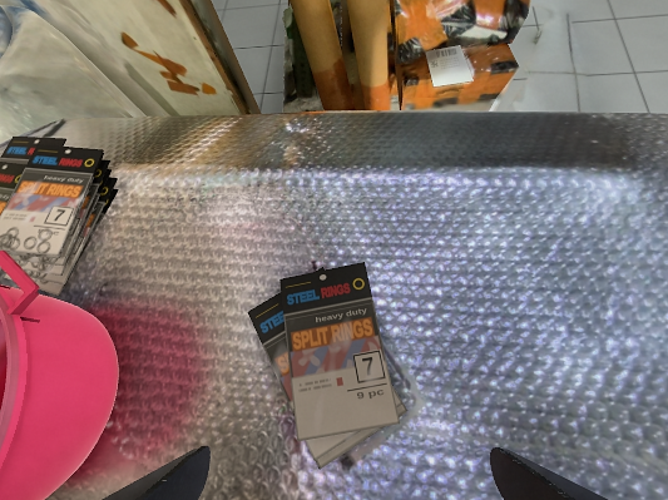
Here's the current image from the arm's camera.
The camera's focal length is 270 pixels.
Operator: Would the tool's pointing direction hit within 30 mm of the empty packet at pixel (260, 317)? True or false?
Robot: False
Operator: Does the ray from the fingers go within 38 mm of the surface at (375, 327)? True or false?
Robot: True
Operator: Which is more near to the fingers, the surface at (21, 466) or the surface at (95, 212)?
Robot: The surface at (21, 466)
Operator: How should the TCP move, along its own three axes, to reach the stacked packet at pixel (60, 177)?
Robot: Left: 269 mm, up: 136 mm and forward: 184 mm
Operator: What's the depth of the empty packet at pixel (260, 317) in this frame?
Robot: Around 206 mm
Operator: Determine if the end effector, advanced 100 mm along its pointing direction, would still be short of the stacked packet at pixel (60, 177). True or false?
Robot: True
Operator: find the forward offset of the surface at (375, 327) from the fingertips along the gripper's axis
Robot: Around 135 mm
